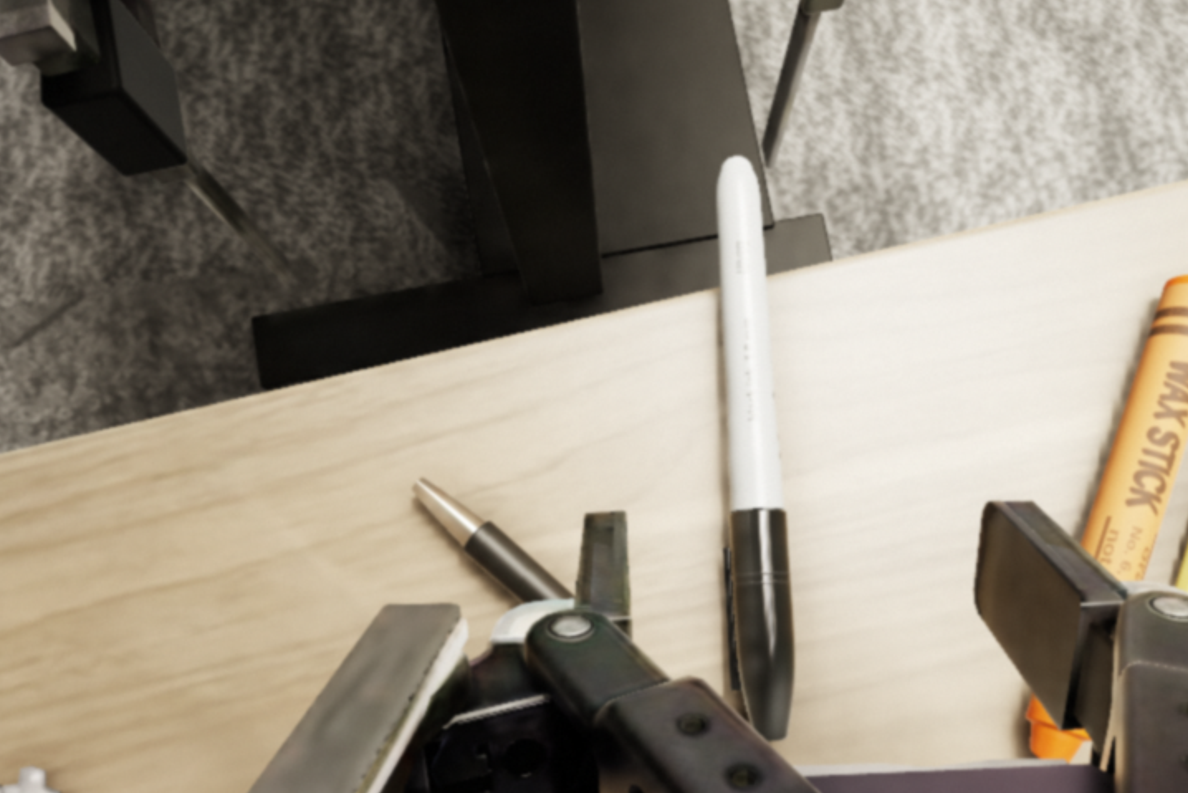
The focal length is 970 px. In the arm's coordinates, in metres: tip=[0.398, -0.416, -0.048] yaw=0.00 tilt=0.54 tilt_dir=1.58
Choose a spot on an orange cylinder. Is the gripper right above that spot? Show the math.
Orange cylinder: pixel (1164, 414)
Spot straight below the gripper: (767, 560)
Error right in the image ~ 0.090 m
Error up in the image ~ 0.029 m
Image right, in the arm's axes = (cos(yaw), sin(yaw)) = (cos(0.00), sin(0.00)) = (1.000, 0.000)
Image up, in the arm's axes = (-sin(yaw), cos(yaw)) = (0.000, 1.000)
Move = error right * image right + error up * image up = 0.090 * (1.000, 0.000) + 0.029 * (0.000, 1.000) = (0.090, 0.029) m
New position = tip + move = (0.398, -0.416) + (0.090, 0.029) = (0.488, -0.387) m
Distance to move = sqrt(0.090**2 + 0.029**2) = 0.095 m
Lined up (within 0.02 m)? 0.095 >= 0.02, so no
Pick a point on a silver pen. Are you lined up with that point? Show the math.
Silver pen: pixel (488, 540)
Spot straight below the gripper: (767, 560)
Error right in the image ~ -0.062 m
Error up in the image ~ 0.007 m
Image right, in the arm's axes = (cos(yaw), sin(yaw)) = (cos(0.00), sin(0.00)) = (1.000, 0.000)
Image up, in the arm's axes = (-sin(yaw), cos(yaw)) = (0.000, 1.000)
Move = error right * image right + error up * image up = -0.062 * (1.000, 0.000) + 0.007 * (0.000, 1.000) = (-0.062, 0.007) m
New position = tip + move = (0.398, -0.416) + (-0.062, 0.007) = (0.336, -0.409) m
Distance to move = sqrt((-0.062)**2 + 0.007**2) = 0.062 m
Lined up (within 0.02 m)? 0.062 >= 0.02, so no
